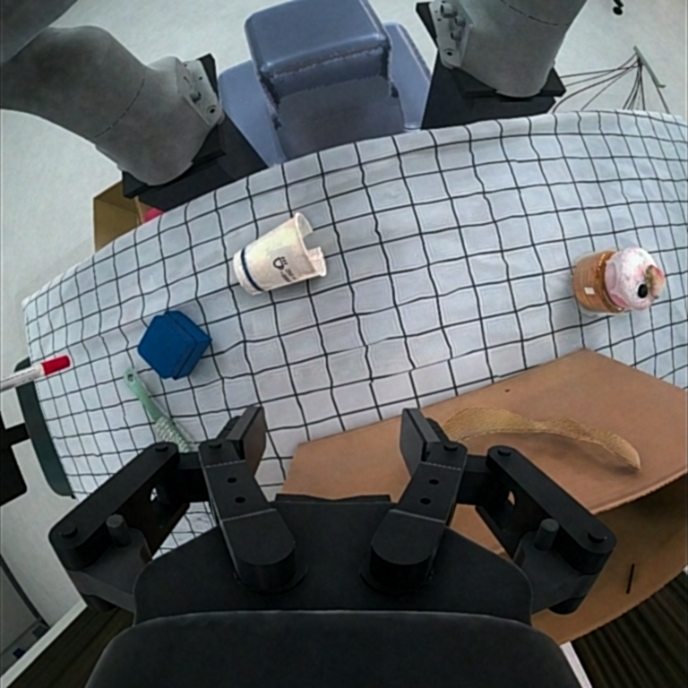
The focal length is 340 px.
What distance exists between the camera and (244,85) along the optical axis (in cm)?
69.7

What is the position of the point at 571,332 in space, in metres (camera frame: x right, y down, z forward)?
(0.295, -0.015, 0.370)

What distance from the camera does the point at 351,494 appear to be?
0.273 metres

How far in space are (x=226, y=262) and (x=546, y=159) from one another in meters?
0.449

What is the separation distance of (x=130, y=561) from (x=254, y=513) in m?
0.035

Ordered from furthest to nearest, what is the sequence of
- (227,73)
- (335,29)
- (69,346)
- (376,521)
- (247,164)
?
(227,73) > (247,164) > (69,346) > (335,29) > (376,521)

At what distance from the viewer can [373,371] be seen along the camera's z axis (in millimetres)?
399

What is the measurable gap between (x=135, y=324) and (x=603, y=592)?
604 millimetres

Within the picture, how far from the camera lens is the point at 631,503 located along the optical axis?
0.220 meters

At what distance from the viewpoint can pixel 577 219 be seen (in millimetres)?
353

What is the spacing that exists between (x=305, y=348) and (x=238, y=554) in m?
0.356

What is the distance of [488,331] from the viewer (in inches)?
15.00

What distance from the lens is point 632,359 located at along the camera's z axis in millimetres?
362

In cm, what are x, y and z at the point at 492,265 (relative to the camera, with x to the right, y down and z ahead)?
(17.8, -9.4, 37.3)

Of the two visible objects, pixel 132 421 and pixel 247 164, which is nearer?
pixel 132 421

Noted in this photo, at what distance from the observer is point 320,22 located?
0.337 metres

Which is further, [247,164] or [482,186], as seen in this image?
[247,164]
